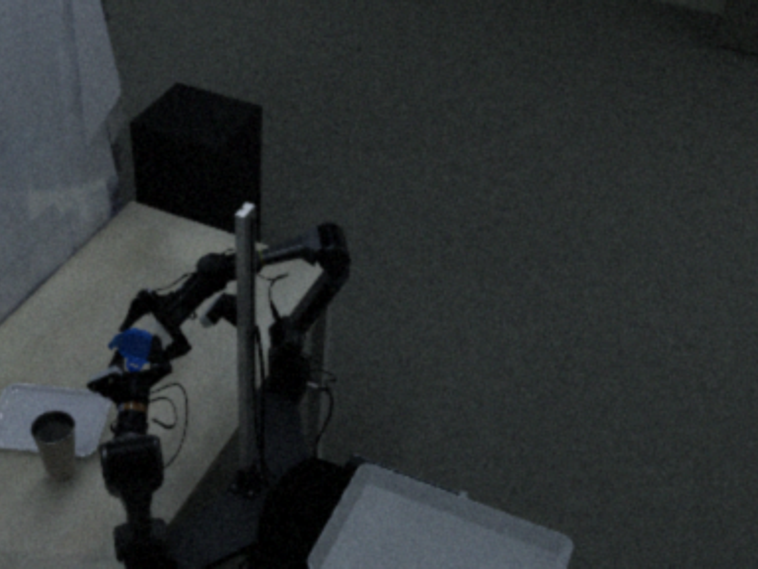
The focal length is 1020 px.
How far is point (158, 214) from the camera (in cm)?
289.8
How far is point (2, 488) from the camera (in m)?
2.16
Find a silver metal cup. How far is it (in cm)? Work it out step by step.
Position in the image: (56, 431)
Edge pixels: (53, 410), (53, 481)
Size in pixels = 481 - 410 = 71 px
Actual size ≈ 15.3 cm
Distance from the camera = focal length · actual size / size in pixels = 1020 · 15.3 / 71 = 219.8 cm
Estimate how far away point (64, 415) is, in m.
2.13
